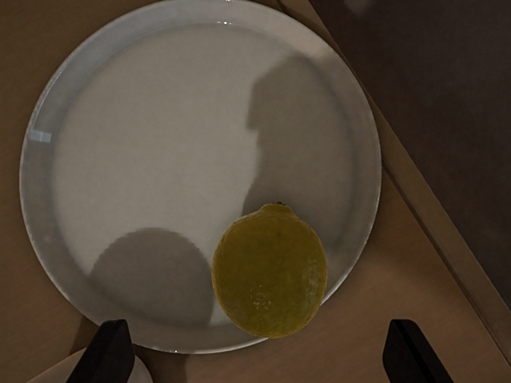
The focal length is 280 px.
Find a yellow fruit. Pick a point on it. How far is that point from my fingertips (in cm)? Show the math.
Where the fingertips would meet: at (257, 310), depth: about 10.8 cm
Yellow fruit: at (280, 285), depth: about 13.9 cm
Ahead = object depth - fingertip depth = 13.9 - 10.8 = 3.1 cm
Right of the fingertips: about 1.2 cm
Down from the fingertips: about 0.1 cm
Straight-line distance = sqrt(ahead^2 + right^2 + down^2) = sqrt(3.1^2 + 1.2^2 + 0.1^2) = 3.3 cm
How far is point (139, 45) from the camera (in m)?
0.225
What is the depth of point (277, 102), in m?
0.219
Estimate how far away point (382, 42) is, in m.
0.333
